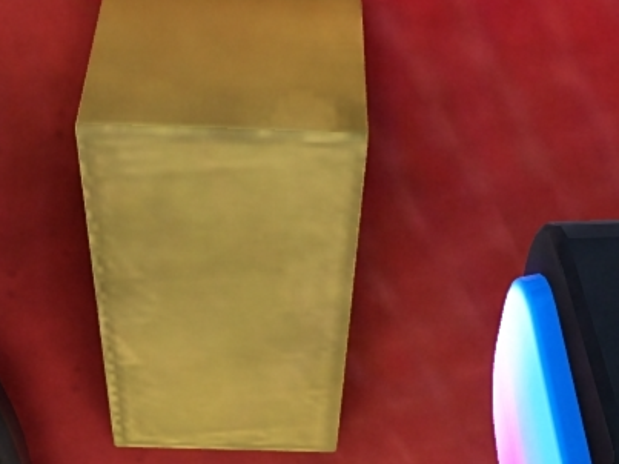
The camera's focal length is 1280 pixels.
1. I want to know how far pixel (559, 79) is from the camera. Report lengths in mm.
153
2. How far is the yellow wedge block located at (237, 237) from me, looking through this camera in mm?
140
3. Tell me which of pixel (593, 258) and pixel (314, 441) is more distant from the lens.
pixel (314, 441)
4. I want to know how far pixel (605, 195) is from the yellow wedge block located at (237, 237). Report lengths in mm.
49
5. What is the direct line distance between pixel (559, 79) and pixel (593, 258) in mm?
70
6. please estimate depth for pixel (605, 195)
Report lengths in mm.
159
7. Give me the depth of pixel (417, 291). Report lengths in mm.
164
